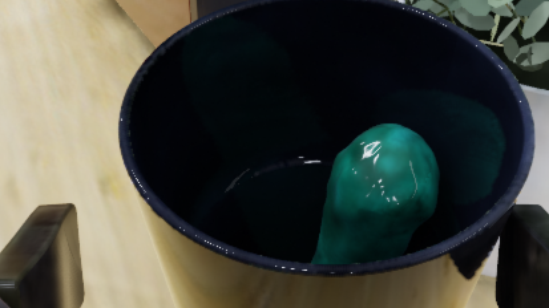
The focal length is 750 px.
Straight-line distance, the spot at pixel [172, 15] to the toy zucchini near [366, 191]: 156 millimetres.
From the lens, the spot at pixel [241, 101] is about 179 millimetres away.
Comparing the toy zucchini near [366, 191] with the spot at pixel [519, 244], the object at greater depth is the toy zucchini near [366, 191].
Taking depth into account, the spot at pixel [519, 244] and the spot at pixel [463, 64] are 43 millimetres apart.
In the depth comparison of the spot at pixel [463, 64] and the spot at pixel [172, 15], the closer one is the spot at pixel [463, 64].
